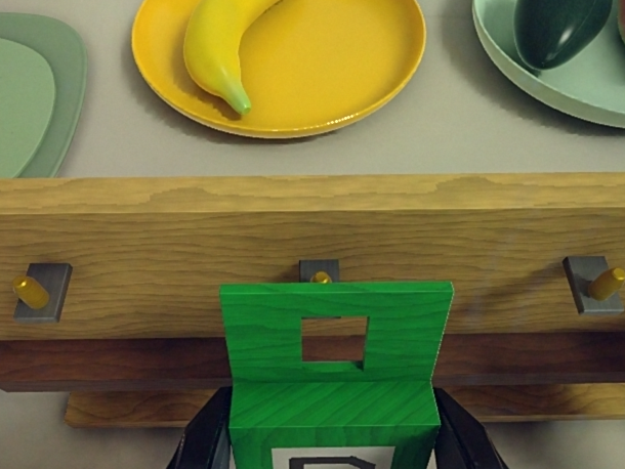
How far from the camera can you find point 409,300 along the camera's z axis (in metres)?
0.10

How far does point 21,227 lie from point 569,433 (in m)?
0.23

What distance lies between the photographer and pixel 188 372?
16.9 centimetres

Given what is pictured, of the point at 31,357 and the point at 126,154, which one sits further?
the point at 126,154

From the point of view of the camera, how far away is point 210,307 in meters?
0.15

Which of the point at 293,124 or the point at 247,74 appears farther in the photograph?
the point at 247,74

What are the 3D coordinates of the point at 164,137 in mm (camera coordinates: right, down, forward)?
(-94, -61, 324)

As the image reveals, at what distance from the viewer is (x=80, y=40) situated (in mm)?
363

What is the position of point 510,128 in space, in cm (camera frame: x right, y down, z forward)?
(12.7, -6.8, 33.1)

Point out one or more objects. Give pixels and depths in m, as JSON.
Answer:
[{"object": "yellow banana", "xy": [224, 6], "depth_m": 0.333}]

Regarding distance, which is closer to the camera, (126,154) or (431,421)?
(431,421)

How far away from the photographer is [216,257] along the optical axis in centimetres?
12.8

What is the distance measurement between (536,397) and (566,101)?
0.593 ft

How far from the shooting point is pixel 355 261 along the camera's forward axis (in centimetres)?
13.2

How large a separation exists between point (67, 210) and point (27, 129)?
248 mm

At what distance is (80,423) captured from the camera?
0.727 feet

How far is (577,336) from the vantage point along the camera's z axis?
0.581 ft

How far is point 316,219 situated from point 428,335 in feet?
0.11
